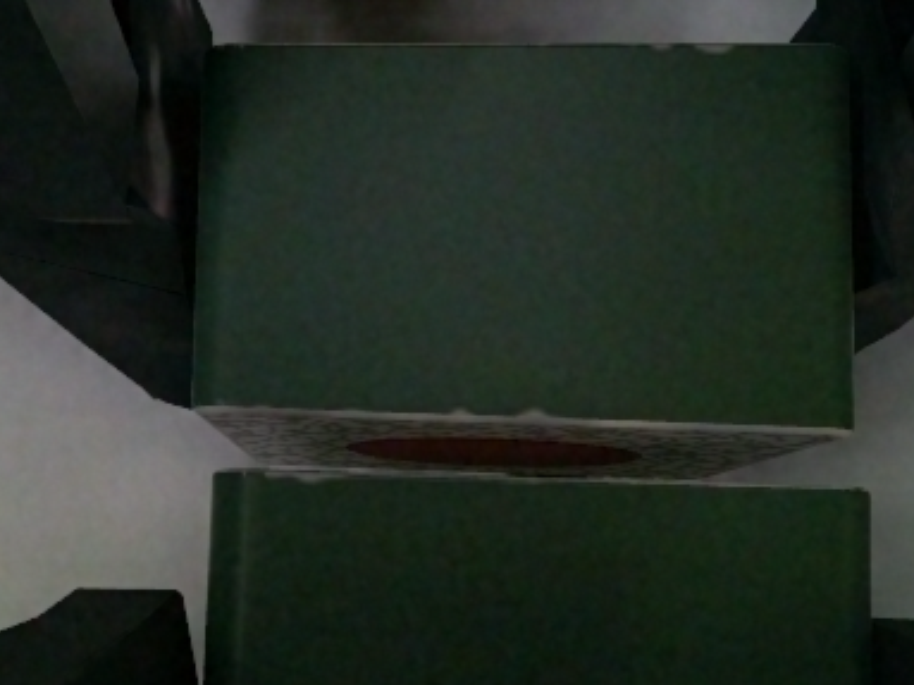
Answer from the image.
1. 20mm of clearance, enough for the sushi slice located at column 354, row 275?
no
